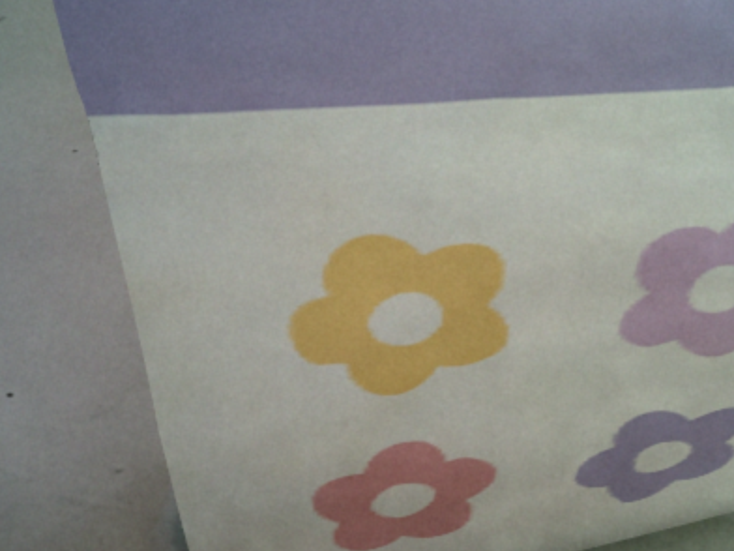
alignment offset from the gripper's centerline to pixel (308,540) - Left: 2.7 cm and down: 5.2 cm
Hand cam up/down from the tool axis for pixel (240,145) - Up
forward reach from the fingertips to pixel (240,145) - 3.8 cm
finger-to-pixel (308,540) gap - 8.4 cm
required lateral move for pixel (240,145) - Left
